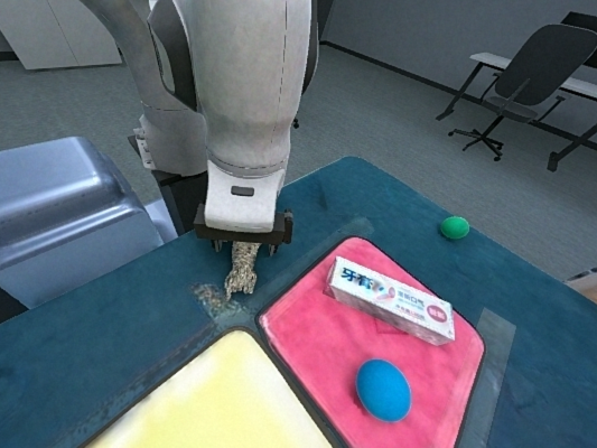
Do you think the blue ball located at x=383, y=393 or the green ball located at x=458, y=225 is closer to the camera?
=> It's the blue ball.
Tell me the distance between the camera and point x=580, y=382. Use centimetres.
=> 37.9 centimetres, roughly.
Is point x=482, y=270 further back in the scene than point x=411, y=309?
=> yes
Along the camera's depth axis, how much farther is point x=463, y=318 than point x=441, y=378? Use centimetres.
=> By about 7.1 centimetres.
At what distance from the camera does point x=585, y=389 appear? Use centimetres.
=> About 37.3 centimetres from the camera.
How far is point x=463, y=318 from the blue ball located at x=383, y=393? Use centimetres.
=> Roughly 24.4 centimetres.
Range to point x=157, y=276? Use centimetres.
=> 32.7 centimetres or so.
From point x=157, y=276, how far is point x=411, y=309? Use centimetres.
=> The distance is about 40.7 centimetres.
